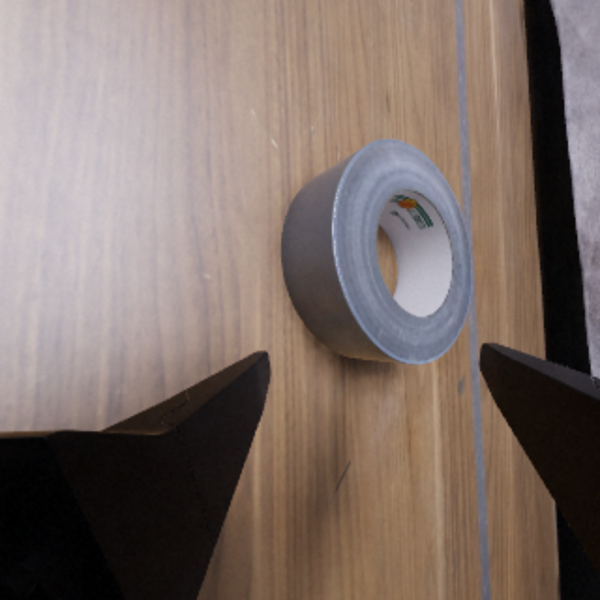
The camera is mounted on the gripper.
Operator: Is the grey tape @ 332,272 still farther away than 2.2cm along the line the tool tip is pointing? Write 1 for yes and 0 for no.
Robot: 1
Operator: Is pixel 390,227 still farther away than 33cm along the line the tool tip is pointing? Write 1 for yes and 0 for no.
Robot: 0
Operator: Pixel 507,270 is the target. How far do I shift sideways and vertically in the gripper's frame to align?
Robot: right by 21.1cm; down by 3.4cm
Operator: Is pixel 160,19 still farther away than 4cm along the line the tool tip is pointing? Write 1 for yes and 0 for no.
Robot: 1
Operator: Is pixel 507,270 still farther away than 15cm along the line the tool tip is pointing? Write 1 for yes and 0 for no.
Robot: 1
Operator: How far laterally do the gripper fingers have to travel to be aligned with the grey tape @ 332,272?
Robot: left by 1.7cm
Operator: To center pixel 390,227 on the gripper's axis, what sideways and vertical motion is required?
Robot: right by 2.6cm; up by 3.6cm
